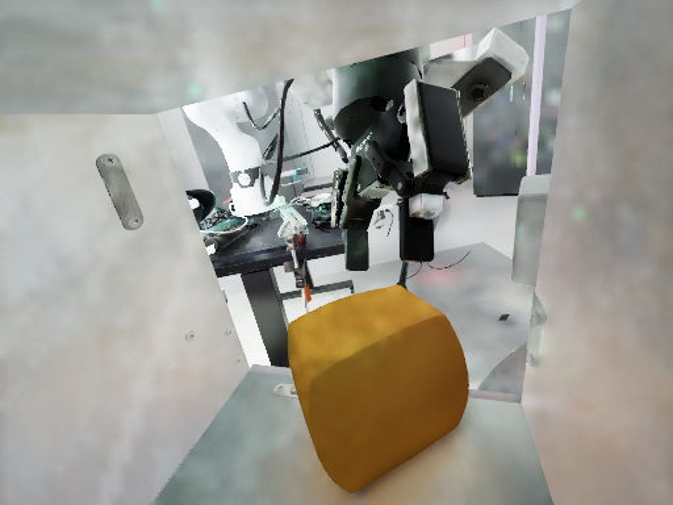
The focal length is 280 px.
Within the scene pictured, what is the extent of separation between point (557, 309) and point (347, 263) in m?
0.15

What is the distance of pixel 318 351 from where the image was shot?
0.497 ft

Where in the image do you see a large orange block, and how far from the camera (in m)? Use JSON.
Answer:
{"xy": [384, 341], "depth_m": 0.149}

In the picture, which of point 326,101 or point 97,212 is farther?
point 326,101

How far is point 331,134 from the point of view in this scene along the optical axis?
12.83 inches

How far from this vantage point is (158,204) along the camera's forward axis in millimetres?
198

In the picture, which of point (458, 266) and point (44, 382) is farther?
point (458, 266)

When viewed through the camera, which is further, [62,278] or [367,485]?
[367,485]

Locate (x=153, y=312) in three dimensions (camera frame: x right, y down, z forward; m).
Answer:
(-0.124, 0.040, 0.192)

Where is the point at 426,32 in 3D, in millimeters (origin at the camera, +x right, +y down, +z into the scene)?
(37, -90, 116)

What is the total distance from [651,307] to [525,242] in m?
0.18

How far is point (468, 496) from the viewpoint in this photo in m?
0.16

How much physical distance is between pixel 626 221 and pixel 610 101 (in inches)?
1.64

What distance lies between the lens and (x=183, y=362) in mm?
213

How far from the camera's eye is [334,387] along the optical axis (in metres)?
0.14

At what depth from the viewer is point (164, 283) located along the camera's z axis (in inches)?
7.91

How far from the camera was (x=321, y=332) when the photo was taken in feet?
0.54

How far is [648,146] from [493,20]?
0.08m
